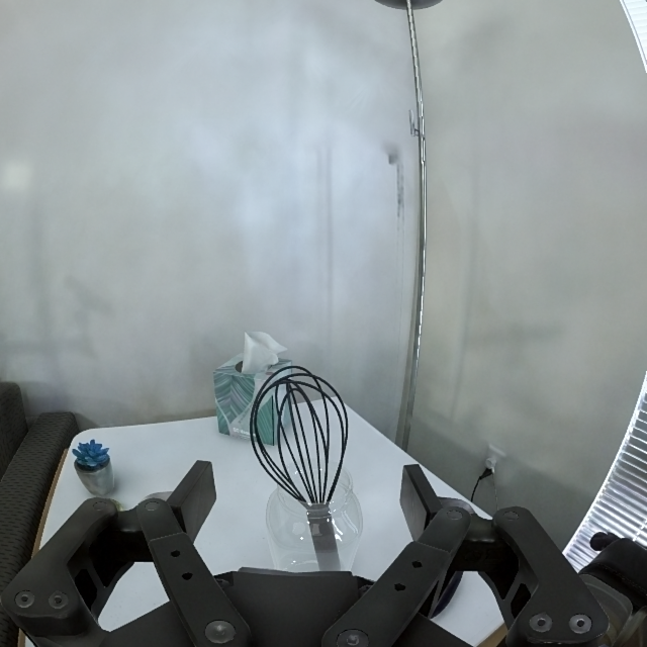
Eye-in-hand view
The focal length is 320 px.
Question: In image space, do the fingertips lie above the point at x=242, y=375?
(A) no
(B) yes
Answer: A

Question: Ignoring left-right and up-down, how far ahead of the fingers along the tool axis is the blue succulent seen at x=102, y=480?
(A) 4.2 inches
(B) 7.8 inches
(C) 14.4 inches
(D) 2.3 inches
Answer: B

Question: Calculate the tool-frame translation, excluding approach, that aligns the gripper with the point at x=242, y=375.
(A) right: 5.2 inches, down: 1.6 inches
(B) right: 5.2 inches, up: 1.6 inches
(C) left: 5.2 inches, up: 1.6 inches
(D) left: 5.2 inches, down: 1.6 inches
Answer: D

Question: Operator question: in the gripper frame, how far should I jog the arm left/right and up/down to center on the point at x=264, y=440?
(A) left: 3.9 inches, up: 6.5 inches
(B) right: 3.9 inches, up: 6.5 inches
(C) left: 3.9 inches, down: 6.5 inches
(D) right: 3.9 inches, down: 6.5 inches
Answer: C

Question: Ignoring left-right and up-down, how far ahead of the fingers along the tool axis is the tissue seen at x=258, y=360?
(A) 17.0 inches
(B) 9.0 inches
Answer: A

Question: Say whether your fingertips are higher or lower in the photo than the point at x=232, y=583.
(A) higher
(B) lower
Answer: A

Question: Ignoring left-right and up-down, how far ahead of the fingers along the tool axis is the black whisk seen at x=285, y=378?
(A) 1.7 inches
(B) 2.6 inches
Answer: B

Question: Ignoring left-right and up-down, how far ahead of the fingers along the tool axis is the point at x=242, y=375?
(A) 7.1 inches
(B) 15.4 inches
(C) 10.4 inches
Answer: B

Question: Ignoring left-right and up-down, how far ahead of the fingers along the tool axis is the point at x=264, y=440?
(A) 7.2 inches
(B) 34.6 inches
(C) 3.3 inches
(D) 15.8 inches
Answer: D

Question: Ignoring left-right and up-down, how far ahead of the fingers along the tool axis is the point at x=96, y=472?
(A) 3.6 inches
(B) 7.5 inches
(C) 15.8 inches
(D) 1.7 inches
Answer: B

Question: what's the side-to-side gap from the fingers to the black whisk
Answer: Left: 0.7 inches.

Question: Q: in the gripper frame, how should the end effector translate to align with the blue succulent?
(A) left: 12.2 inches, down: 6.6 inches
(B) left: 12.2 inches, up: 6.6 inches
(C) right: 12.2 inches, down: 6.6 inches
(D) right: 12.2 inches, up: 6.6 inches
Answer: A

